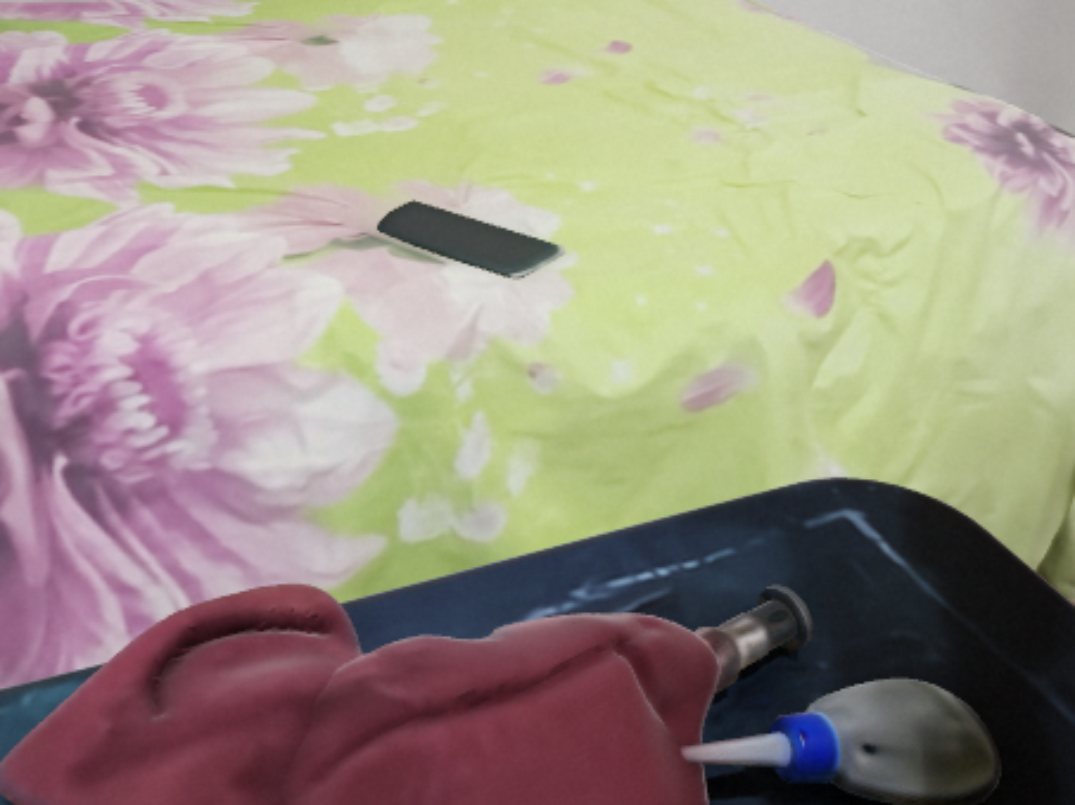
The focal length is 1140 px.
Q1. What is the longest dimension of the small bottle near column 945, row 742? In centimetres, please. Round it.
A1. Approx. 6 cm

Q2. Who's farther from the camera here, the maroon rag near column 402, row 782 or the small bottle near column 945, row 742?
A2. The small bottle

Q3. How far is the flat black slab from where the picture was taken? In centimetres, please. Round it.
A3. Approx. 91 cm

